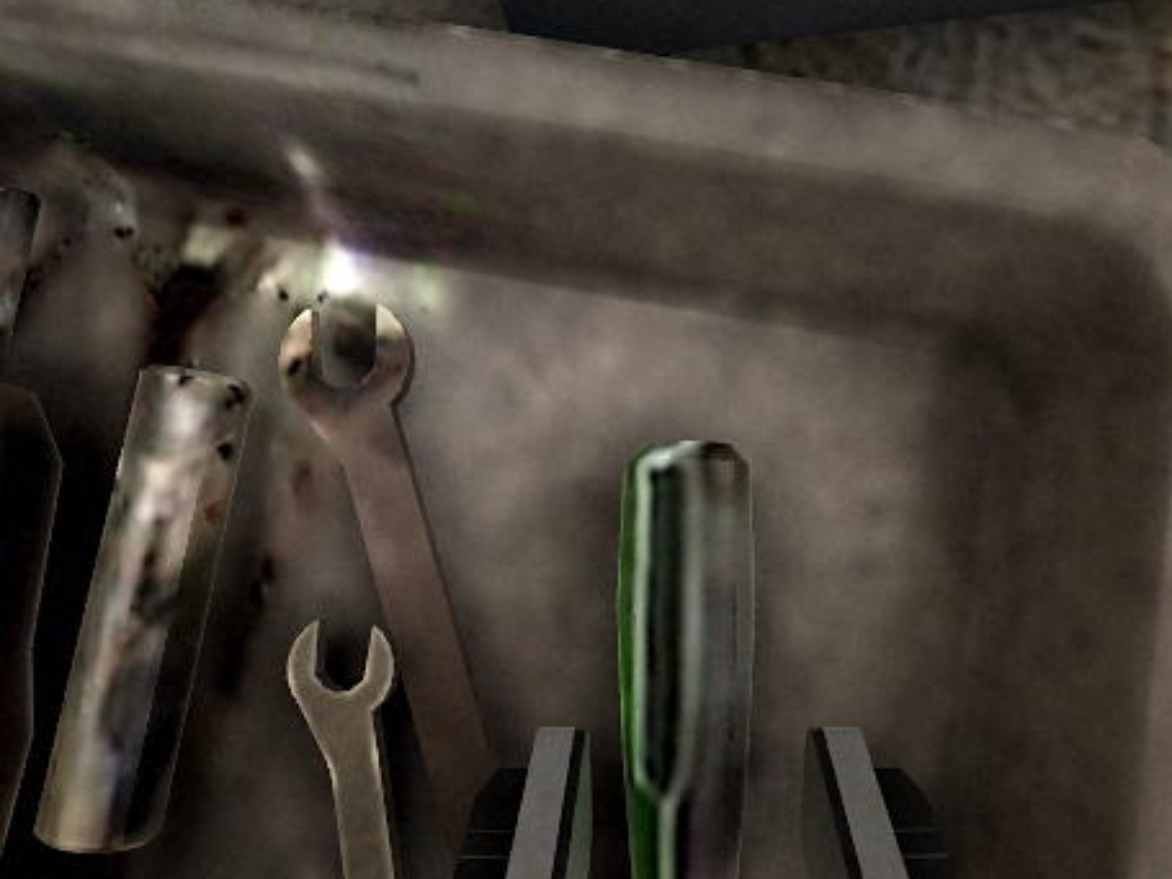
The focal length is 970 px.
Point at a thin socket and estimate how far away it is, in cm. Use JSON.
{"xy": [135, 725], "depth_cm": 14.1}
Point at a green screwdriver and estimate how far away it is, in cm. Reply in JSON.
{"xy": [663, 725], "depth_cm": 13.6}
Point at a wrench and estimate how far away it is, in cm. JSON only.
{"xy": [367, 769], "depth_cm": 14.6}
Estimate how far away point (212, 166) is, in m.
0.161
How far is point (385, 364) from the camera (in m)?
0.160
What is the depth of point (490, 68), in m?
0.142
